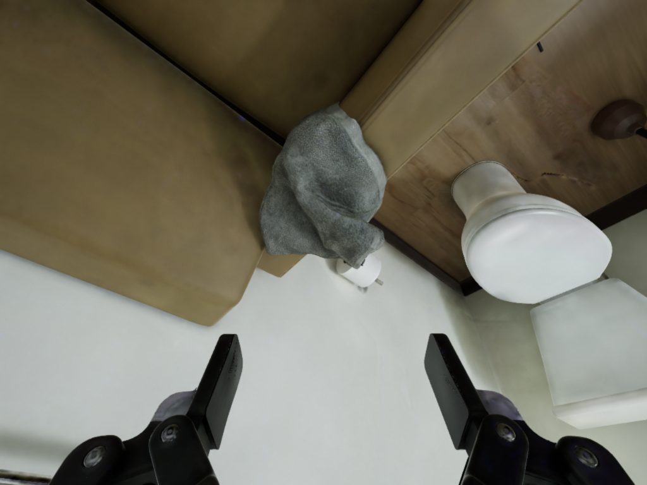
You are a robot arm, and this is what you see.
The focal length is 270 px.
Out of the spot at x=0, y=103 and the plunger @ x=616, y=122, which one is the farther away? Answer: Ranking the spot at x=0, y=103 and the plunger @ x=616, y=122 by depth, the farther comes out as the plunger @ x=616, y=122.
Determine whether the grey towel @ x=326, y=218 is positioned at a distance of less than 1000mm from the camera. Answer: yep
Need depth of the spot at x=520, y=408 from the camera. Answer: In camera coordinates, the spot at x=520, y=408 has a depth of 1166mm.
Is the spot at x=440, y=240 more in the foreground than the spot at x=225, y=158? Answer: nope
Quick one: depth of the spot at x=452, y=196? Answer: The spot at x=452, y=196 lies at roughly 1299mm from the camera.
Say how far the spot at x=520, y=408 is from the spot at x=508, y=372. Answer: The distance separating the spot at x=520, y=408 and the spot at x=508, y=372 is roughly 147mm.
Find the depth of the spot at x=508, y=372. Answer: The distance from the camera to the spot at x=508, y=372 is 1268mm.
